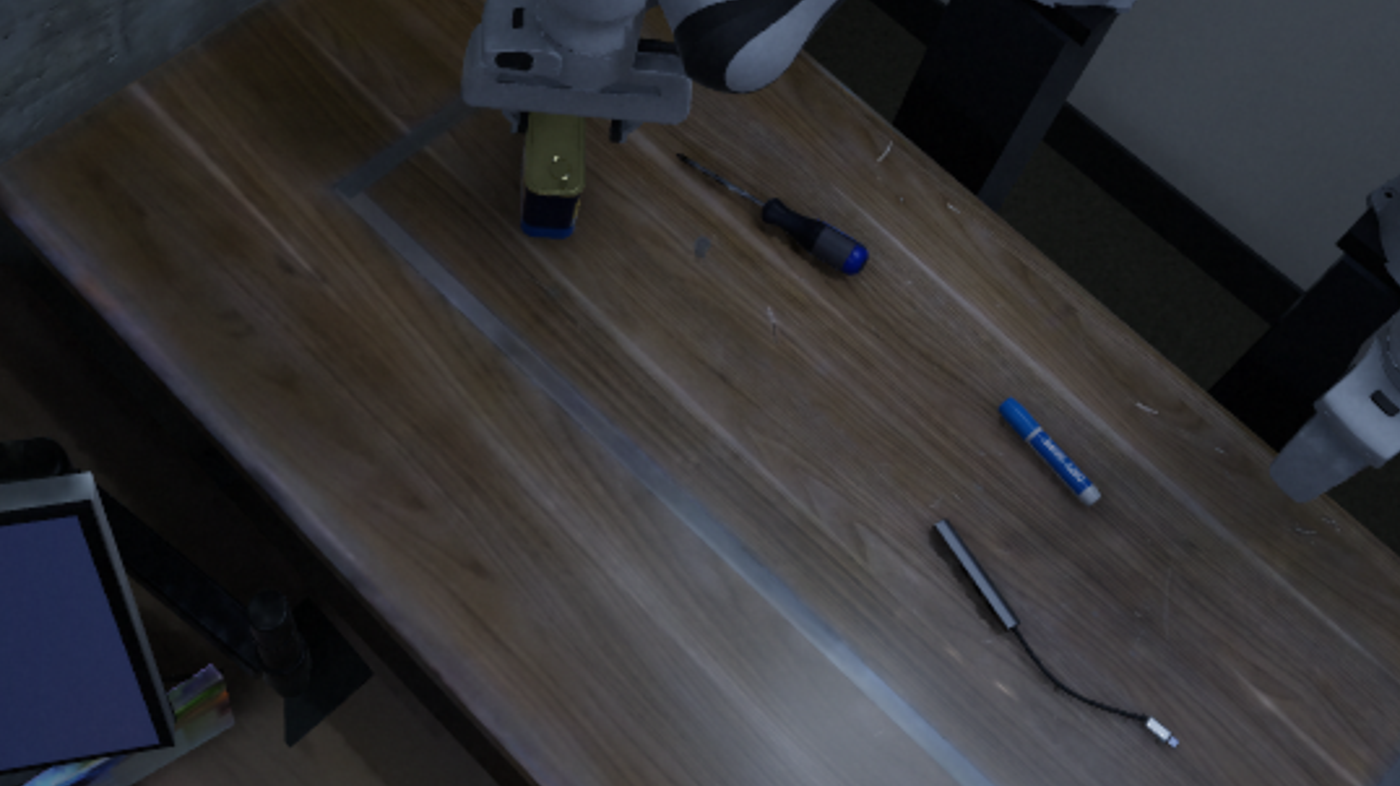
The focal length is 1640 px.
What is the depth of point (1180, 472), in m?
1.525
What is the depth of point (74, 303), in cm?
181.7
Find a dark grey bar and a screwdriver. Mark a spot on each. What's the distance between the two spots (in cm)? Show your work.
Dark grey bar: pixel (979, 584), depth ≈ 143.1 cm
Screwdriver: pixel (844, 248), depth ≈ 155.8 cm
Difference across the image ≈ 31.9 cm
Depth difference = 155.8 - 143.1 = 12.7 cm
Straight-line distance = sqrt(difference across the image^2 + depth difference^2) = sqrt(31.9^2 + 12.7^2) = 34.3 cm
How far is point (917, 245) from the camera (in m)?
1.610
